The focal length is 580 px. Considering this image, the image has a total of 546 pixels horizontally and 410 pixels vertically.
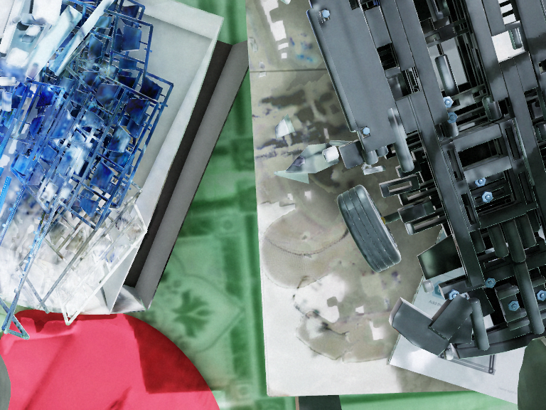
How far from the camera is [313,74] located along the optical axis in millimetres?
382

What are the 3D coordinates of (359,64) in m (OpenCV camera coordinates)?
(0.045, -0.073, 0.302)

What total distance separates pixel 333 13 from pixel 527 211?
0.501 feet

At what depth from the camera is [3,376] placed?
0.103 meters

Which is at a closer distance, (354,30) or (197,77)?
(354,30)

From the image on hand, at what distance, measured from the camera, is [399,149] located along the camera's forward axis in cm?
31.1

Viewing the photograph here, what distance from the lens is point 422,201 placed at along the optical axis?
0.333 meters

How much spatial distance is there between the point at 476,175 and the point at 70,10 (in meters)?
0.430

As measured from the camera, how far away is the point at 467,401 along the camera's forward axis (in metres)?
0.682

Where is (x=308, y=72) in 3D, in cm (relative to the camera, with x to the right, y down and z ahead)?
(2.4, -8.8, 38.1)

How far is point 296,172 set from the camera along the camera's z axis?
354mm

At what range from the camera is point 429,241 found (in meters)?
0.403

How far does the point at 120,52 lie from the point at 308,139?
0.838ft

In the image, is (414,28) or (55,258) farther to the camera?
(55,258)

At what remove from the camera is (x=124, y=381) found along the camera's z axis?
635 millimetres

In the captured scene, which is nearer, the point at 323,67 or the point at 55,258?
the point at 323,67

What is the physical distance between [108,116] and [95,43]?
7.4cm
